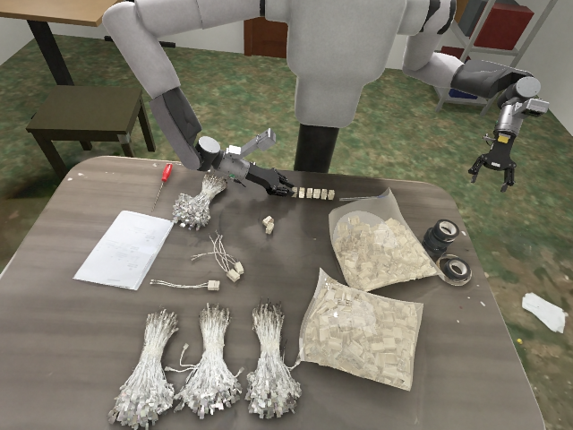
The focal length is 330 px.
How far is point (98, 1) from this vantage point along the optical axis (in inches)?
72.91

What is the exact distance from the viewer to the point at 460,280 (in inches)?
32.71

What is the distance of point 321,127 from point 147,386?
79.3 centimetres

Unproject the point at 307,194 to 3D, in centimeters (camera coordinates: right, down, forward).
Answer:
(6.2, -5.9, 96.4)

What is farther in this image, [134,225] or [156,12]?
[134,225]

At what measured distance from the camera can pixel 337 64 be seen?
0.817 metres

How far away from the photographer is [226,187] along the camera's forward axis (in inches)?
37.90

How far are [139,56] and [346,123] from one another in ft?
1.854

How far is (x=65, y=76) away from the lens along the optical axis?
200.6 centimetres

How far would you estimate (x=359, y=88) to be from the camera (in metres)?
0.889

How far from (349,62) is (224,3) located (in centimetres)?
32.0

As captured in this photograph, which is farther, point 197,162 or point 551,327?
point 551,327

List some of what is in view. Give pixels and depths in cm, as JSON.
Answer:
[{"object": "black tape roll", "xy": [453, 274], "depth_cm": 82.5}, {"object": "white instruction sheet", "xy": [138, 245], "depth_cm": 81.3}]

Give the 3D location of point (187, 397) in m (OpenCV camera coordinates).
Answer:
(-0.175, 0.322, 0.579)

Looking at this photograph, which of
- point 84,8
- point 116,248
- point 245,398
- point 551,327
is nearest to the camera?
point 245,398

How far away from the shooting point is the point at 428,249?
34.24 inches

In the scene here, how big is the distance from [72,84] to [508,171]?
239.3cm

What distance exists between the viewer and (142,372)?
60.6 cm
